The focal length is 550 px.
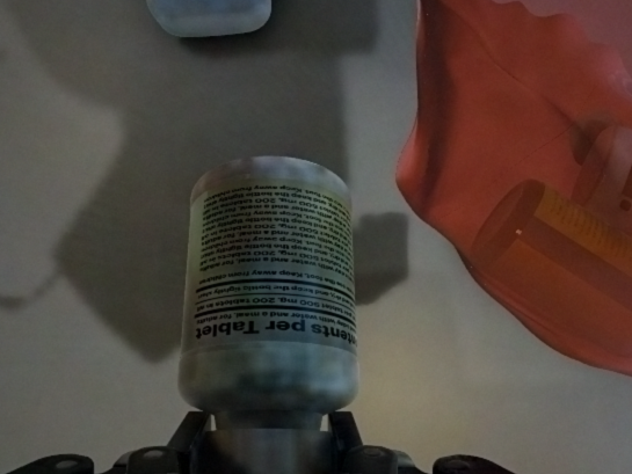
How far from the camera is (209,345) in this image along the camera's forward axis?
0.151 m

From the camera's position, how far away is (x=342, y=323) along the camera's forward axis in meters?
0.161

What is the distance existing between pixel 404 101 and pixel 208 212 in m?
0.158

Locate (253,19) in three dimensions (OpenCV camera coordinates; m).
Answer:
(-0.031, -0.106, 0.272)

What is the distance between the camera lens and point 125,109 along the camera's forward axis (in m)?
0.296

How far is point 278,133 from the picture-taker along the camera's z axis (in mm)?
293

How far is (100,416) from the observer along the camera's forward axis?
0.960 ft

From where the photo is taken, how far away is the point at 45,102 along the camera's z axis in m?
0.297

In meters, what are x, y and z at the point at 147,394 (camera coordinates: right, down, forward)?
(-0.091, 0.085, 0.292)

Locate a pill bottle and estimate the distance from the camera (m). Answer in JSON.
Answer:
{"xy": [251, 319], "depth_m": 0.149}

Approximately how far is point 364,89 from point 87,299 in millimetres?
185

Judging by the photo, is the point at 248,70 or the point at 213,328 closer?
the point at 213,328

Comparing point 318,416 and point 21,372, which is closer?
point 318,416

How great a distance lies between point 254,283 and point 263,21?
176mm

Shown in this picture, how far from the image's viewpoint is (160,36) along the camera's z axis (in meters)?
0.296

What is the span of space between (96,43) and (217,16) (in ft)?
0.254

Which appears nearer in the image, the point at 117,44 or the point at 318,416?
the point at 318,416

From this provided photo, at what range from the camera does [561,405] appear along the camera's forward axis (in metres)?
0.285
